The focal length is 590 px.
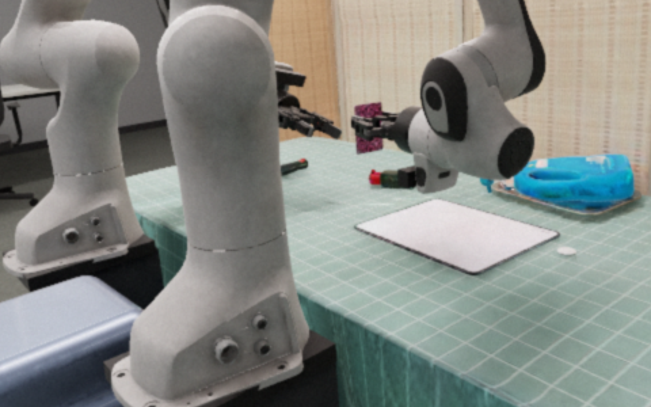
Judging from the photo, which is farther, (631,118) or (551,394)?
(631,118)

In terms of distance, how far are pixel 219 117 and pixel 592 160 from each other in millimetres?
877

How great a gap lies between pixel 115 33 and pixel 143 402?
57.7cm

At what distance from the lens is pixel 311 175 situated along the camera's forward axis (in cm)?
148.2

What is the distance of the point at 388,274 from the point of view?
898mm

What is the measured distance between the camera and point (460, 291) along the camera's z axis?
0.827 meters

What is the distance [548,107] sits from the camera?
128.6 centimetres

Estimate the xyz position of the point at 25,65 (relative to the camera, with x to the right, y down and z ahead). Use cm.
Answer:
(-48.4, -22.5, 97.2)

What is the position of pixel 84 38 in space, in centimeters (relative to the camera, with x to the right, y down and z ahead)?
(-36.9, -25.5, 91.4)

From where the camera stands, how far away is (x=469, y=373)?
645 millimetres

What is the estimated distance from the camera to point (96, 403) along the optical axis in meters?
0.751

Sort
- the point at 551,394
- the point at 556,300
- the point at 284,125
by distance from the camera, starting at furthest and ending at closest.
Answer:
the point at 284,125
the point at 556,300
the point at 551,394

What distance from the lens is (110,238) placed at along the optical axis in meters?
1.038

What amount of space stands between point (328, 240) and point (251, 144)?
1.607ft

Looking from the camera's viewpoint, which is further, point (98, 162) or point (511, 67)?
point (98, 162)

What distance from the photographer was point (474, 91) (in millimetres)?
703

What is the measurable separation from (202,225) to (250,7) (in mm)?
237
